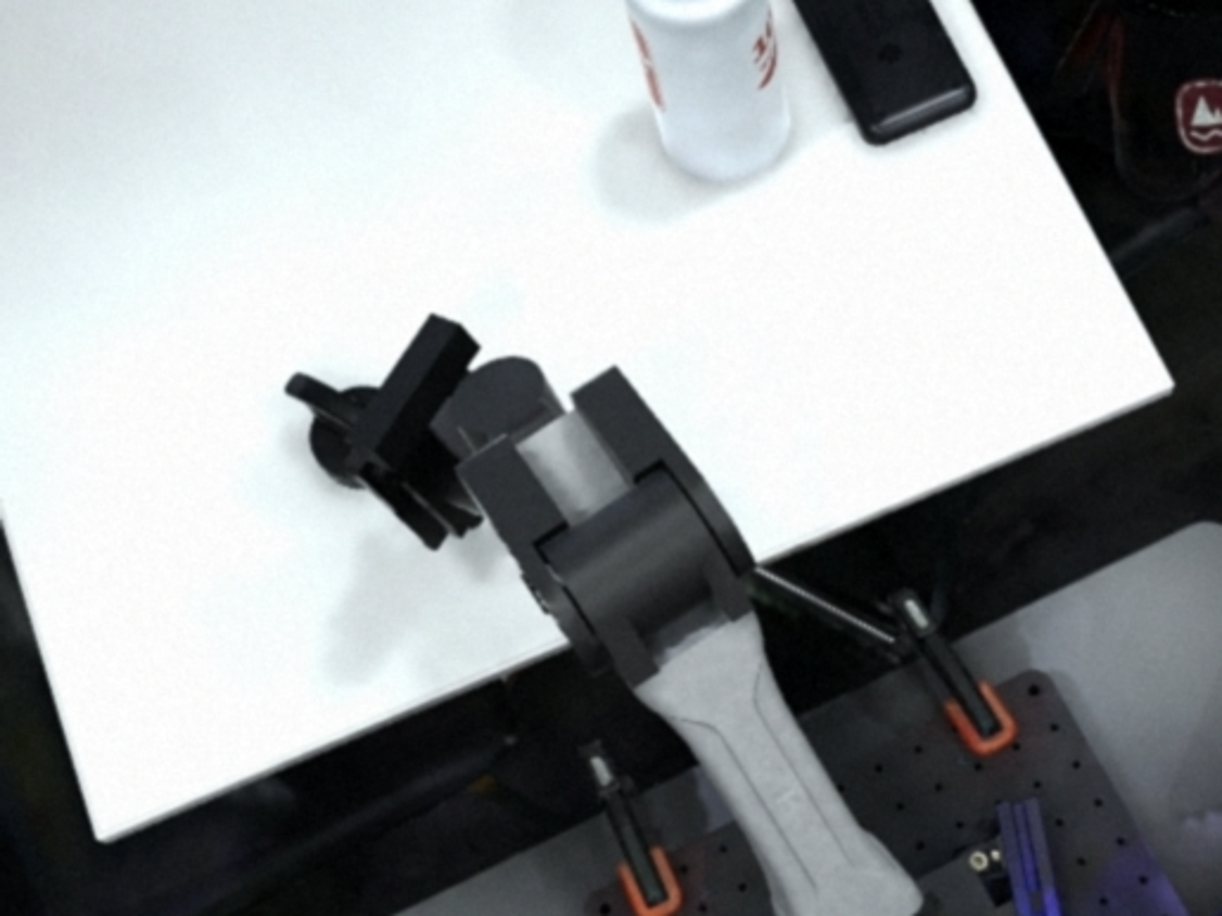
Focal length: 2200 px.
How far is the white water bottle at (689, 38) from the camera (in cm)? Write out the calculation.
Actual size: about 8.8 cm
Endpoints: (638, 49), (773, 22)
Size in pixels = sqrt((773 - 638)^2 + (49 - 22)^2) = 138 px
Depth = focal length * actual size / size in pixels = 2200 * 8.8 / 138 = 140.3 cm
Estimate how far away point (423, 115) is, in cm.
158.0
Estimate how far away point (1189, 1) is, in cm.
162.9
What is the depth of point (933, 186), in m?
1.517
